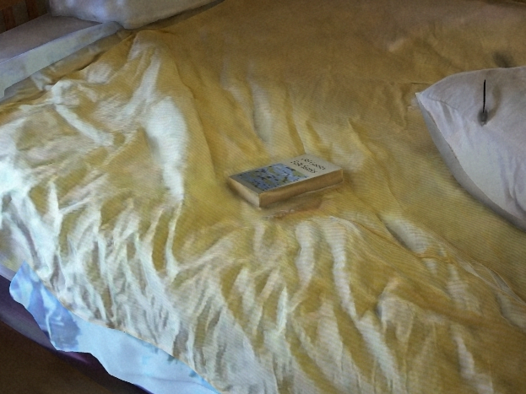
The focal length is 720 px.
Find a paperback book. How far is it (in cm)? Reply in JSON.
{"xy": [301, 179], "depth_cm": 139.9}
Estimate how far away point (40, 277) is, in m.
1.446
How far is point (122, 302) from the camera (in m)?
1.355
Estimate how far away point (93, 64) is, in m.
1.890
